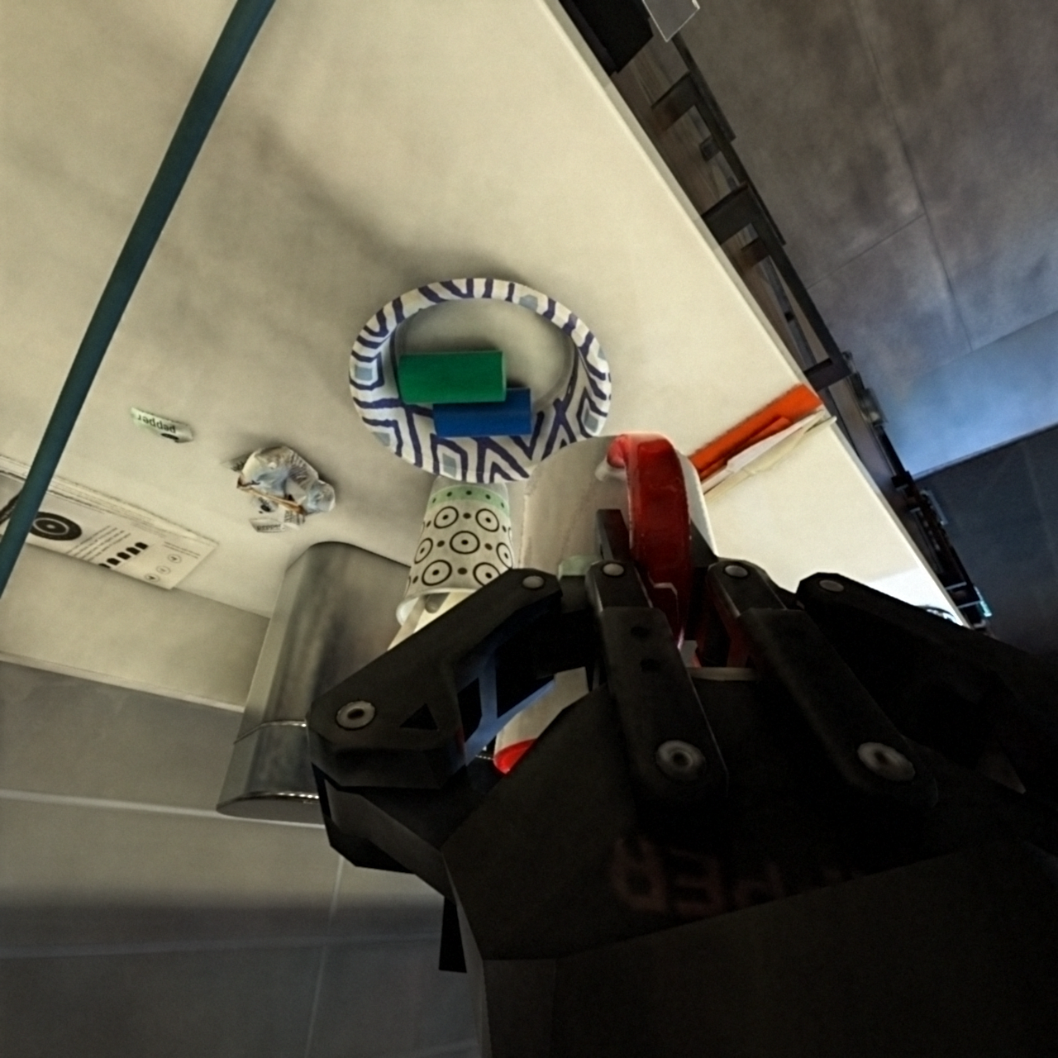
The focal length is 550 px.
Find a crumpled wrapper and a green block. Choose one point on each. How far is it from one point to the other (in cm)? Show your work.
Crumpled wrapper: pixel (307, 498), depth ≈ 40.5 cm
Green block: pixel (420, 374), depth ≈ 31.5 cm
Offset in the image plane ≈ 12.2 cm
Depth offset = 40.5 − 31.5 = 9.0 cm
Total distance = √(offset in the image plane² + depth offset²) = √(12.2² + 9.0²) = 15.2 cm
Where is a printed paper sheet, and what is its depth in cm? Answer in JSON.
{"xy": [136, 536], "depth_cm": 49.5}
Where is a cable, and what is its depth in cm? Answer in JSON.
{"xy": [167, 192], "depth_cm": 20.4}
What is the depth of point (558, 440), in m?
0.357
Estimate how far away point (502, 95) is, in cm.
22.8
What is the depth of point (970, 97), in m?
0.937
